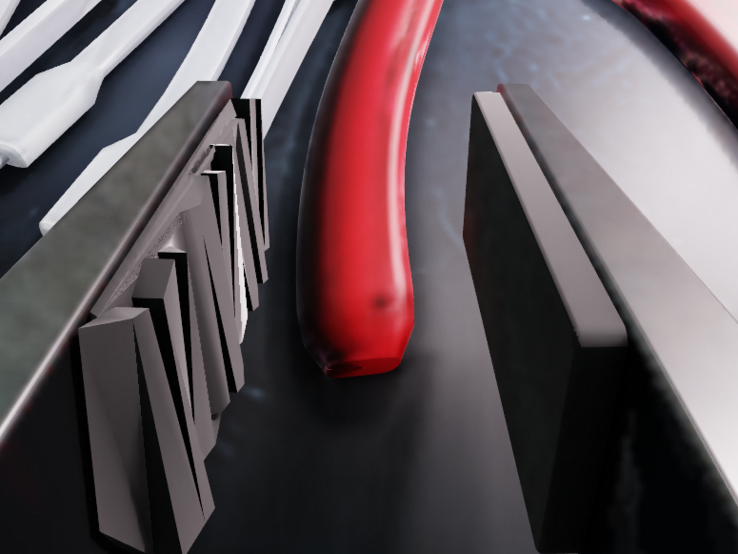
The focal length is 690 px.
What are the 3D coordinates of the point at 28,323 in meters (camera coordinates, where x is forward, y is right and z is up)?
(0.038, -0.018, -0.002)

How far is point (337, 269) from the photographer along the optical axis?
0.300 feet

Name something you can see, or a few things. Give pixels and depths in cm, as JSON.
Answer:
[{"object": "white cable", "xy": [49, 21], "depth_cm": 11.5}]

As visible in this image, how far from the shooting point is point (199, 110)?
0.069 m

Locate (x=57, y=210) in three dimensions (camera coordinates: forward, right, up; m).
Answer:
(0.101, -0.044, 0.009)

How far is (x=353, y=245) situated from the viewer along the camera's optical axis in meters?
0.093

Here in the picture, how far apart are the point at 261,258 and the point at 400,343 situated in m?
0.021

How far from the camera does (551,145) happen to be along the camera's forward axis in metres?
0.061

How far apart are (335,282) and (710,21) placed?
0.084 meters

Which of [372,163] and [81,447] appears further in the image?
[372,163]

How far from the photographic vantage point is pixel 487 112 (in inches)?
2.80

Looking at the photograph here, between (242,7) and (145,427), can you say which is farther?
(242,7)

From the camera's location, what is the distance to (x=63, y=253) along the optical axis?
4.5cm

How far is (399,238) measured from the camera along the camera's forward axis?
0.094 m

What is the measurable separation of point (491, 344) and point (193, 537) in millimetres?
31

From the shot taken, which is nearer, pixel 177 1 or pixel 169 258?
pixel 169 258

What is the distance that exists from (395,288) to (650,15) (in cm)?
8.0

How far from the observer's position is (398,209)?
9.7 cm
